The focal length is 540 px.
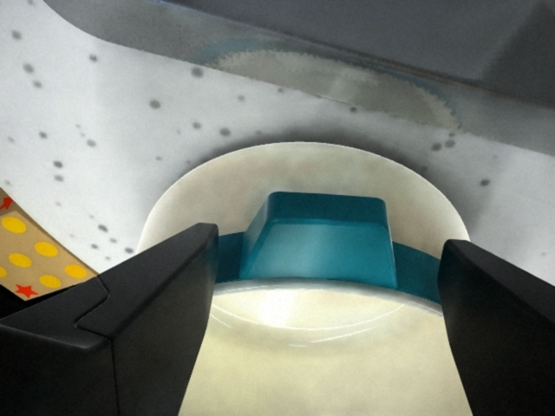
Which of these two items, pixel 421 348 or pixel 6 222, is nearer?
pixel 421 348

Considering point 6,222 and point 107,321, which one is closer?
point 107,321

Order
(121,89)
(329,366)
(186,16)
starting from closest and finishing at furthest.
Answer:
(186,16) < (121,89) < (329,366)

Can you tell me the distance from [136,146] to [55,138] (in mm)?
26

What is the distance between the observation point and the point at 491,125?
15.7 centimetres

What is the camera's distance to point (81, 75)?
0.156 meters

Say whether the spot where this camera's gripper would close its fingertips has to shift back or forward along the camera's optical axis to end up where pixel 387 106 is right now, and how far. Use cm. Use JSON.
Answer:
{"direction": "forward", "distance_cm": 4.3}

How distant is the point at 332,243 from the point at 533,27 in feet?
0.373

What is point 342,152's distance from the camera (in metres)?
0.158

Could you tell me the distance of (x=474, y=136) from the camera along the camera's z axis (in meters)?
0.163

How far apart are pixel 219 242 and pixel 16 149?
0.288 feet

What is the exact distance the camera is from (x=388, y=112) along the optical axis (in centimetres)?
15.6

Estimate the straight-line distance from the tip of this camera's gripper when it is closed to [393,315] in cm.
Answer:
12.7

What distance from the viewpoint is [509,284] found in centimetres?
8.4

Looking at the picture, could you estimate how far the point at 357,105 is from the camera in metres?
0.155

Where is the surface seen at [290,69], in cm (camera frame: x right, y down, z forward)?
(0.3, -3.8, 14.7)

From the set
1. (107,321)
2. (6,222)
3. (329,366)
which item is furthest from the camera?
(6,222)

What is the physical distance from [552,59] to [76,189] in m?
0.161

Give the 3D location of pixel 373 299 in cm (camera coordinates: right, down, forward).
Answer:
(3.9, 3.7, 22.1)

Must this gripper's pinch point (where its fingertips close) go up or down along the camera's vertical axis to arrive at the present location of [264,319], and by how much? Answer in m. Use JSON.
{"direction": "down", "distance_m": 0.039}

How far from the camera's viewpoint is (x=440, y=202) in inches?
6.45

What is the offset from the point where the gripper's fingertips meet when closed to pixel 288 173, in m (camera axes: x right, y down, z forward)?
(-0.008, -0.019, 0.038)

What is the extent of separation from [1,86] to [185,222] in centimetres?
7.0

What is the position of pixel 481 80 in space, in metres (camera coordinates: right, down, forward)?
(0.057, -0.035, 0.150)

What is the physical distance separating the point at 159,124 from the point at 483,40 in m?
0.101

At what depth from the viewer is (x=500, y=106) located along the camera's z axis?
0.151 meters

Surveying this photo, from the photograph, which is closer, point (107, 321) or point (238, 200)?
point (107, 321)
